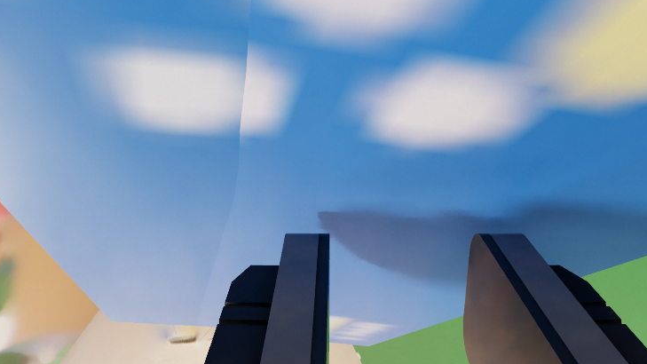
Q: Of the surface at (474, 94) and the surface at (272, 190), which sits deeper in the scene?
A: The surface at (272, 190)
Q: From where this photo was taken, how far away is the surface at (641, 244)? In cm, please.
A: About 9.8 cm
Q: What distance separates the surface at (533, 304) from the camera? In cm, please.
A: About 6.9 cm
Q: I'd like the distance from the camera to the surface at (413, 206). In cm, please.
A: About 9.0 cm
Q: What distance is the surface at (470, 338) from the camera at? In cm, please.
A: About 9.2 cm
